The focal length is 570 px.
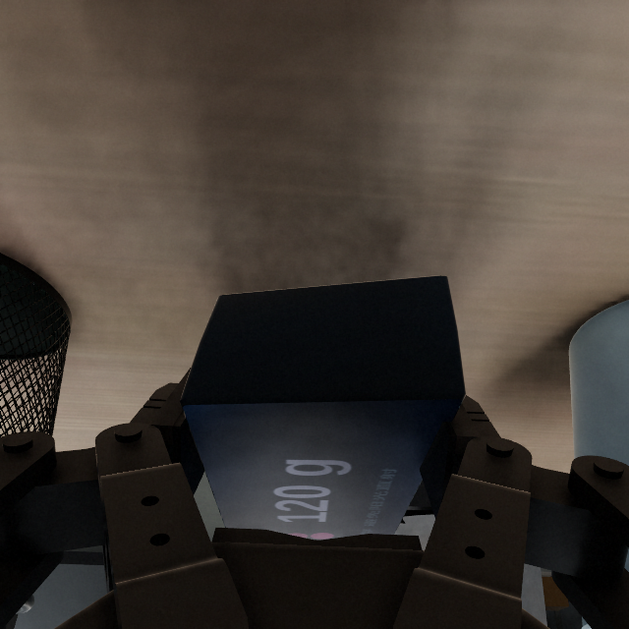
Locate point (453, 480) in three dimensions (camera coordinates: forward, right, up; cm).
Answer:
(9.0, 2.2, -2.6)

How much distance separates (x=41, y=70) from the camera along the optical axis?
13.5 centimetres

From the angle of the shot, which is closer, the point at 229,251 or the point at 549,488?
the point at 549,488

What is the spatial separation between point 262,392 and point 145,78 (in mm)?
80

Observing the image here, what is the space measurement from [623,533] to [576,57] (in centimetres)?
9.9

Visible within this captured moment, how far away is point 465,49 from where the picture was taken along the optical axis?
0.127 meters

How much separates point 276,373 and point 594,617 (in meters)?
0.071

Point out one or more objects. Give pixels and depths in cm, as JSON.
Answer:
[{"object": "black mesh pen holder", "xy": [42, 314], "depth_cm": 21.9}, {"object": "dark blue box", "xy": [338, 431], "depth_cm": 12.5}]

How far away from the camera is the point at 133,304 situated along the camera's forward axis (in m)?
0.215

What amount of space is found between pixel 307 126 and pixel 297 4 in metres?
0.031

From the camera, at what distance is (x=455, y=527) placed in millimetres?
79

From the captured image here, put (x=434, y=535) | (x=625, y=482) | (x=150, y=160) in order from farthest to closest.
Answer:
(x=150, y=160), (x=625, y=482), (x=434, y=535)

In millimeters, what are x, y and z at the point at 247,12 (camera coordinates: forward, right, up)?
(122, -14, 64)

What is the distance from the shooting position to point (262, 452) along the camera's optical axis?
5.23 inches

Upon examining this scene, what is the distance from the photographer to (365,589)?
7.5 centimetres

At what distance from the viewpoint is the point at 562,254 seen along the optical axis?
184mm

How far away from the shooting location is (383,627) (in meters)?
0.069

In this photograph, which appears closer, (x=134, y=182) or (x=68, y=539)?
(x=68, y=539)
